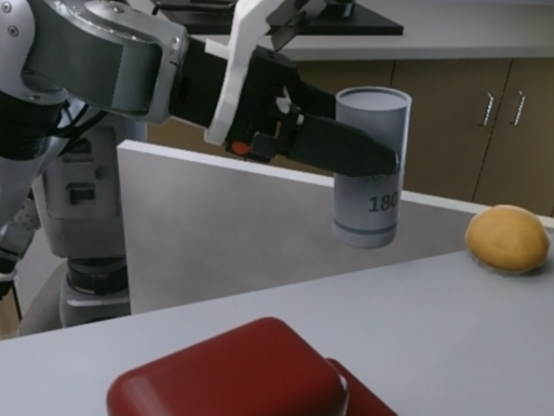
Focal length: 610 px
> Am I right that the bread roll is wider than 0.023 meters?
Yes
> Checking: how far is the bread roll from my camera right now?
About 0.402 meters from the camera.
